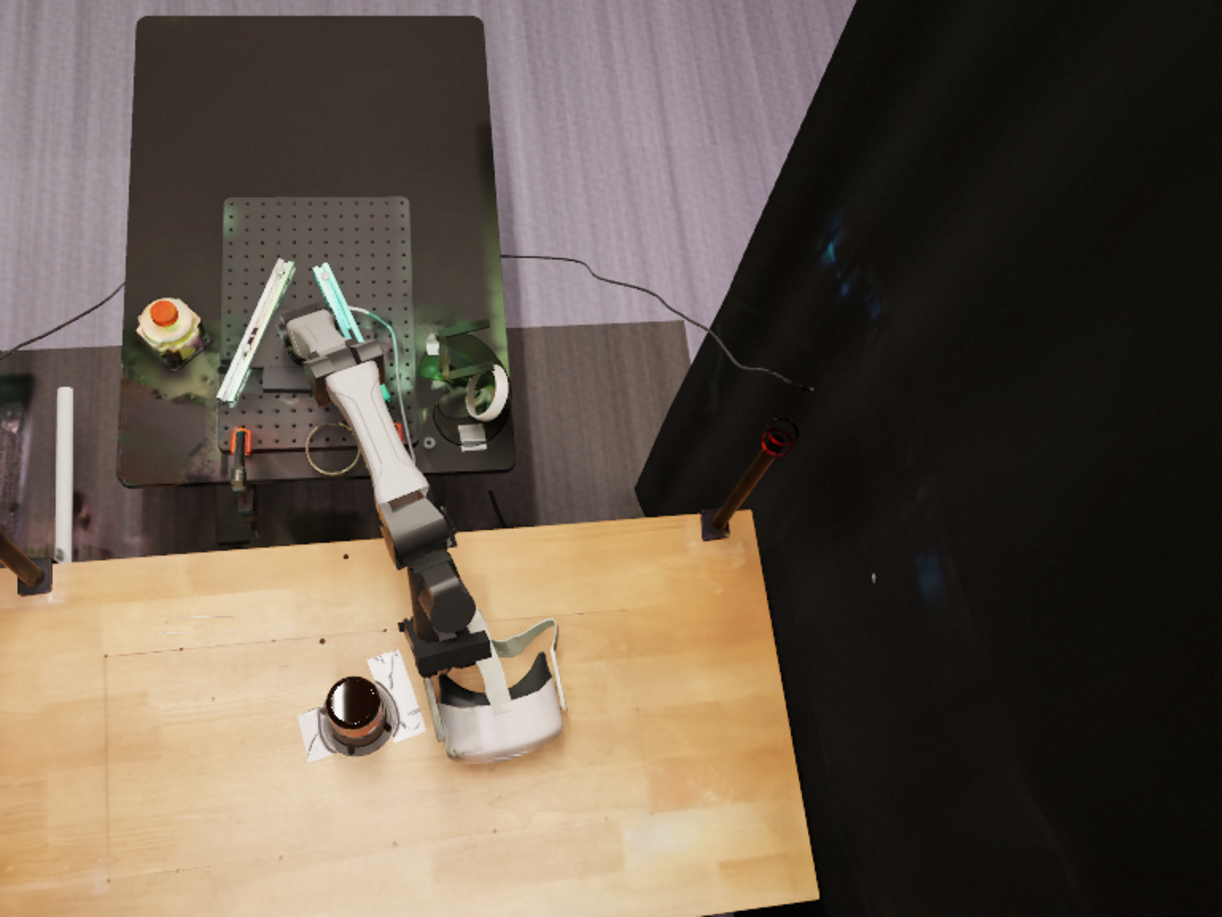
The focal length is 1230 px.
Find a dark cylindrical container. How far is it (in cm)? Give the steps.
Pixel: (352, 720)
Endpoints: (354, 677), (354, 737)
Size in pixels = 737 − 677 = 60 px
True size ≈ 8.2 cm
Distance from the camera = focal length × true size ÷ size in pixels = 1230 × 8.2 ÷ 60 = 168.1 cm
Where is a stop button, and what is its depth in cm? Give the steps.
Pixel: (180, 344)
Endpoints: (146, 307), (195, 356)
Size in pixels = √((195 − 146)² + (356 − 307)²) = 69 px
True size ≈ 10.4 cm
Distance from the camera = focal length × true size ÷ size in pixels = 1230 × 10.4 ÷ 69 = 185.4 cm
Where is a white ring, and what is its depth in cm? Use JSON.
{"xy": [482, 408], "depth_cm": 189.8}
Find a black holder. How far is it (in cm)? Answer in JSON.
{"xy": [377, 734], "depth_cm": 172.5}
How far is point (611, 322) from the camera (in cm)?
303.4
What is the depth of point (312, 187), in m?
2.089
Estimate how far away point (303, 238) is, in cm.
203.6
